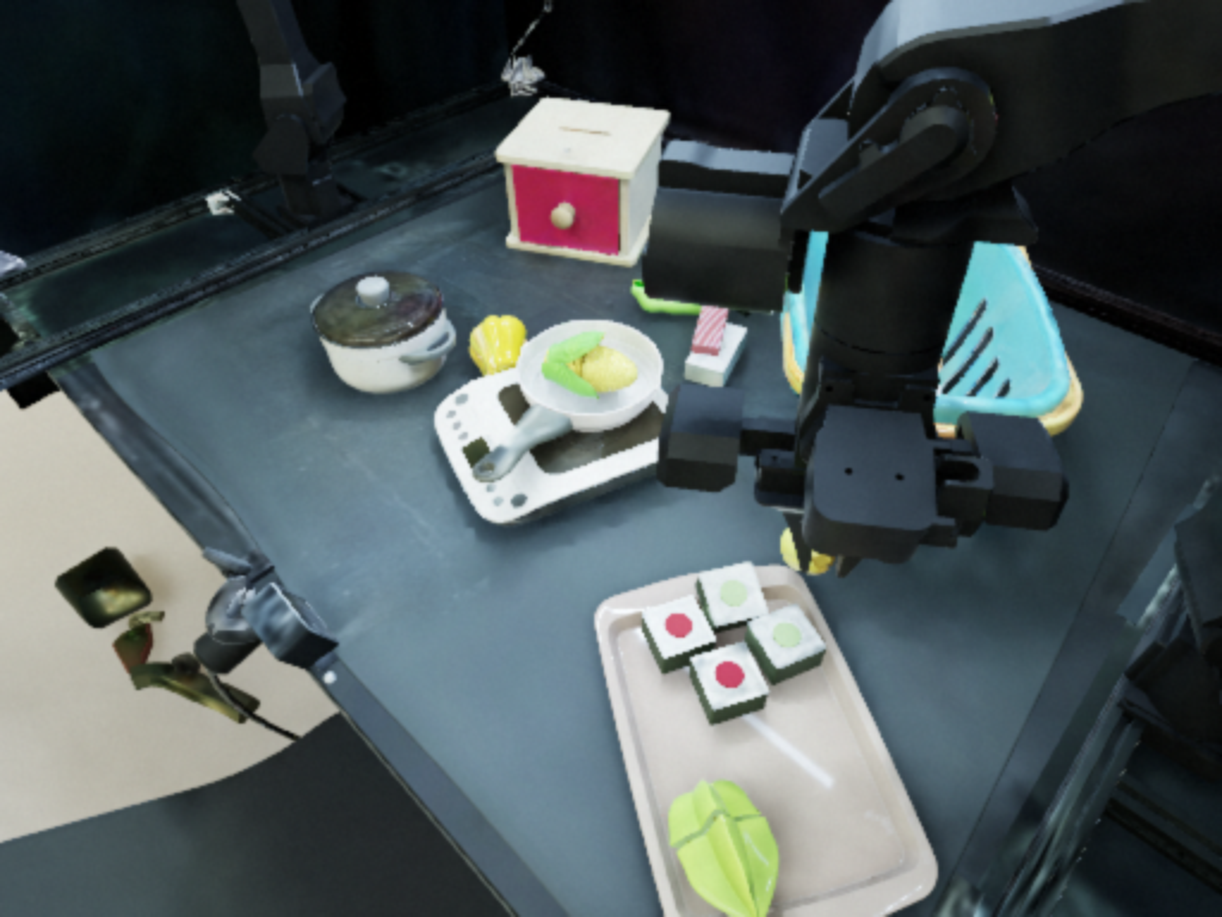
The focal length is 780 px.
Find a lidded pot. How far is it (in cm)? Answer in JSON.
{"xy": [399, 318], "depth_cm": 66.1}
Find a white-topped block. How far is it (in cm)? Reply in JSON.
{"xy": [788, 631], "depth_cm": 49.8}
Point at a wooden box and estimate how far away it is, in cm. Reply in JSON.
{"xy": [566, 185], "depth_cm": 79.5}
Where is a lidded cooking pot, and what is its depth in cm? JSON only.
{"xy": [404, 376], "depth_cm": 68.1}
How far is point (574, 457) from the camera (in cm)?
59.6
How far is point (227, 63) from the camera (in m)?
0.921
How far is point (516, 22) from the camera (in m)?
1.115
